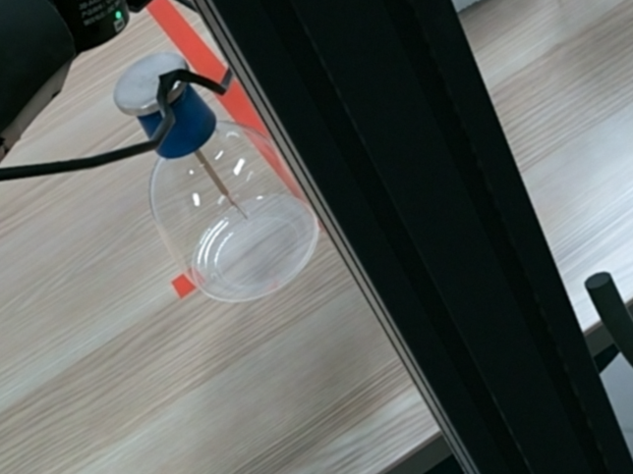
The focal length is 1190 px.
Q1. How far does the camera sit from point (528,184)?
A1. ~73.3 centimetres.

Q2. Which of these two is further from the camera: point (43,124), point (427,182)?
A2. Point (43,124).

Q3. Measure the straight-line distance from point (481,387) to point (427,182).
A3. ~11.1 centimetres.

Q4. For the log: distance between point (349,421) and point (282,397)?
A4. ~4.8 centimetres.

Q5. Estimate how far from the lens point (481,387) is.
A5. ~45.2 centimetres.

Q6. What depth would a depth sensor at the camera report for point (349,421)?
A6. ~66.9 centimetres.

